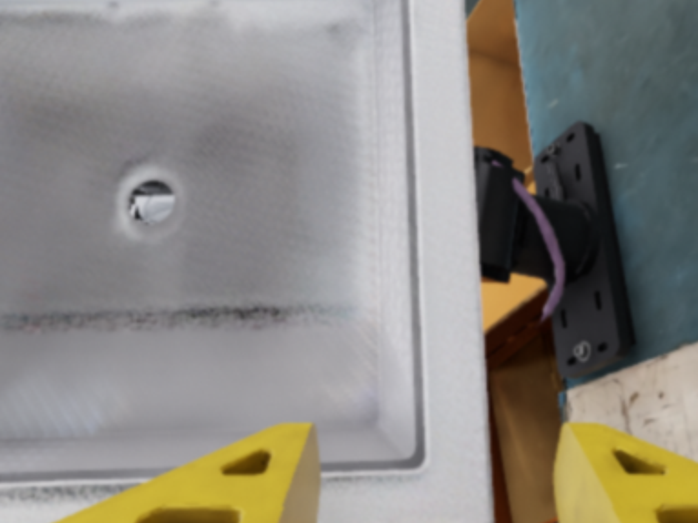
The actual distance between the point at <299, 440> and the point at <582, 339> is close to 47.7 centimeters.
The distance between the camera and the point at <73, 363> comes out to 16.8 centimeters.
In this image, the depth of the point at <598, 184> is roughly 55.7 centimeters.
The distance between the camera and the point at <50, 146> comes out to 18.1 centimeters.
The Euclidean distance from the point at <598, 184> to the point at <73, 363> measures 47.0 centimeters.
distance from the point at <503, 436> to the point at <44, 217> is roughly 135.9 centimeters
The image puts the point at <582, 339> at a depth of 53.7 centimeters.
